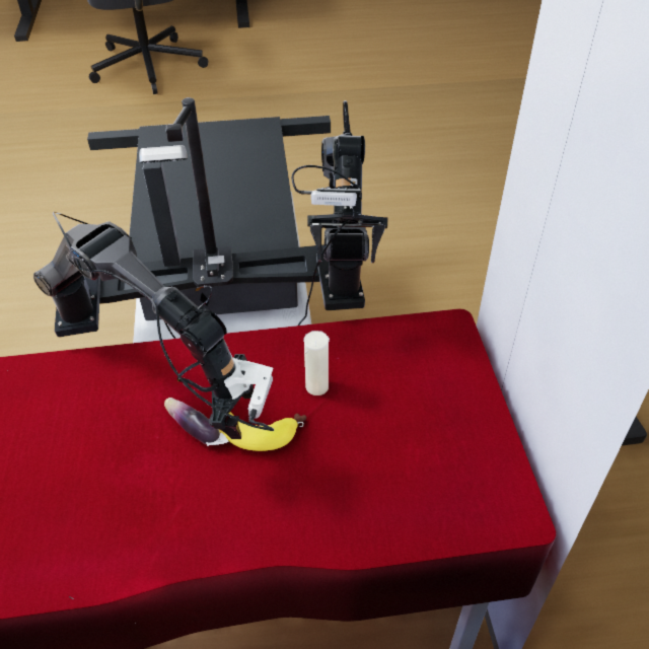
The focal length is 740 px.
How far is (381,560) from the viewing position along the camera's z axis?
132.7 cm

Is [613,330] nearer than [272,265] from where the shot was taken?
Yes

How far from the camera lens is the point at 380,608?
1.454 m

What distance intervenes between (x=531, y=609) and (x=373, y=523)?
19.69 inches

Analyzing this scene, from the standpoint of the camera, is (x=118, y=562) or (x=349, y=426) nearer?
(x=118, y=562)

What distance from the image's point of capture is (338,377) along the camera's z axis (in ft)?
5.303

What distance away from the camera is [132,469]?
1.461 metres

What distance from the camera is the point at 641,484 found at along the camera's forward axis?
7.498 ft

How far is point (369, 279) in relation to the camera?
2.926 meters

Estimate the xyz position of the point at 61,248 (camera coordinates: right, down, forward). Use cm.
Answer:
(-50.6, -14.5, 142.5)

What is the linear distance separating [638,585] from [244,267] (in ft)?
4.590

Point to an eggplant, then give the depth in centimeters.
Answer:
(196, 419), 148.2 centimeters

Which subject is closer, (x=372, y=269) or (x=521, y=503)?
(x=521, y=503)

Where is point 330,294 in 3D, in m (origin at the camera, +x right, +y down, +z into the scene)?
(0.013, -0.069, 1.698)

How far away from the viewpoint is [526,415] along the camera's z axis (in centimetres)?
151.7

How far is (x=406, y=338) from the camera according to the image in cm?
169.5

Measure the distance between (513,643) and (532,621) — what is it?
19.5cm

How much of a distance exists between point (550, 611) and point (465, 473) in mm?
822

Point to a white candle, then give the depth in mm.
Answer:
[314,386], 1560 mm
